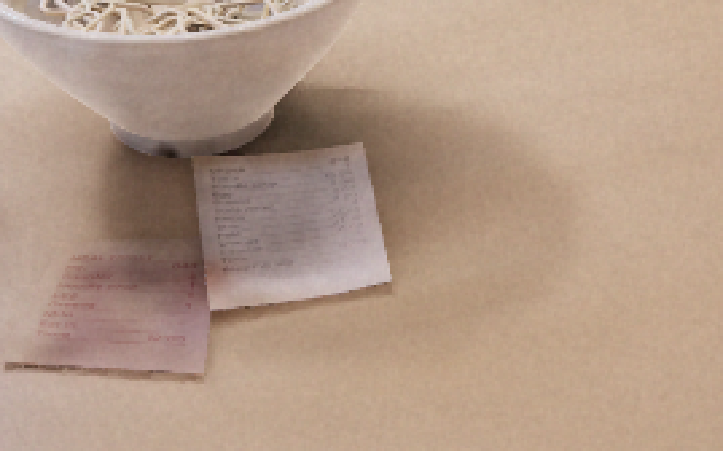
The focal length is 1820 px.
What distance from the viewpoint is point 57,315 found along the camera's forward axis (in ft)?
2.608

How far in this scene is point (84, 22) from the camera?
882 millimetres

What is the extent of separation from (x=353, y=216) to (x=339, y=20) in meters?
0.091

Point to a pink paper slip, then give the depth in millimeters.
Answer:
(146, 288), 809 millimeters

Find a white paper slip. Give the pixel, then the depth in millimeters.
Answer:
(251, 256), 823 millimeters

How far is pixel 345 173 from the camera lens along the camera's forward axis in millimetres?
880

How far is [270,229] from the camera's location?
842mm

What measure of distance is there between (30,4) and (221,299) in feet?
0.675

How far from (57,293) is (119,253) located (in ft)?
0.125

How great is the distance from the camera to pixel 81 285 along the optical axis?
81.2 cm

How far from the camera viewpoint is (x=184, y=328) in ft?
2.570

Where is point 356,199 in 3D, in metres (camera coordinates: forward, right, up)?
(0.860, -0.003, 0.012)

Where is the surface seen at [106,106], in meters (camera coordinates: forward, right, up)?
(0.854, -0.120, 0.056)

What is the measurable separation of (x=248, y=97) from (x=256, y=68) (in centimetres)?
3.0

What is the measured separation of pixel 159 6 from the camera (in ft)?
2.940

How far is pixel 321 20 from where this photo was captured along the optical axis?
2.700ft
